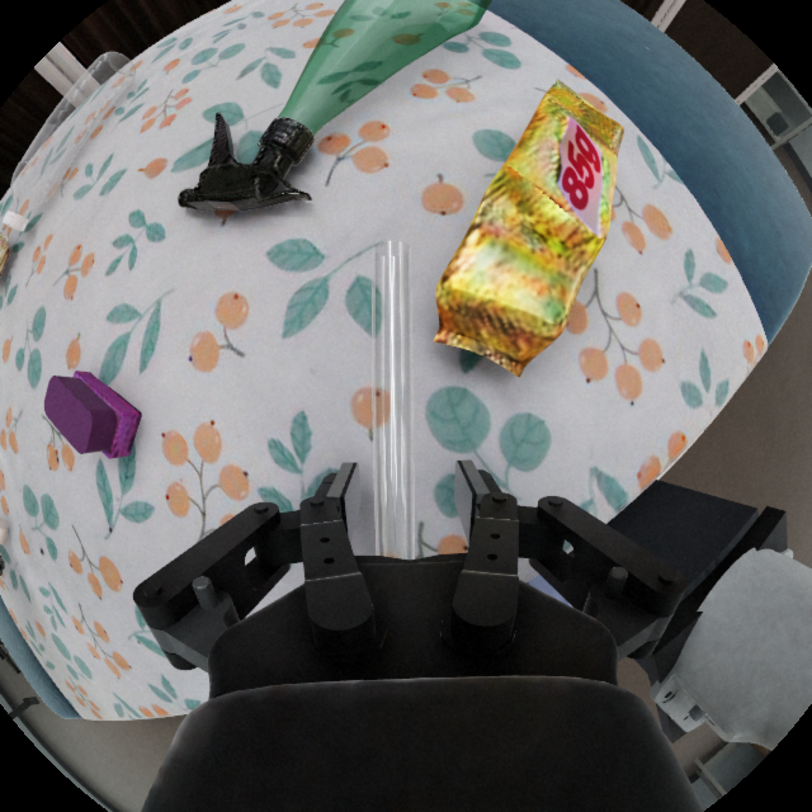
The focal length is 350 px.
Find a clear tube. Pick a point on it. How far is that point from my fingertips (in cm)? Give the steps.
Where the fingertips would meet: pixel (407, 485), depth ≈ 15.1 cm
Clear tube: pixel (393, 327), depth ≈ 15.6 cm
Forward = object depth − fingertip depth = 15.6 − 15.1 = 0.5 cm
Right of the fingertips ≈ -0.6 cm
Down from the fingertips ≈ -7.1 cm
Distance = √(forward² + right² + down²) = √(0.5² + (-0.6)² + (-7.1)²) = 7.1 cm
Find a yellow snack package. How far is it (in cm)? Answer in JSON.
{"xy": [546, 234], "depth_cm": 13.2}
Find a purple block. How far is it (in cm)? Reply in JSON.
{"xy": [107, 428], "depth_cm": 14.8}
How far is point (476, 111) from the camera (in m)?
0.18
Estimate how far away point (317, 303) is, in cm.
17.7
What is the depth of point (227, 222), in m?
0.18
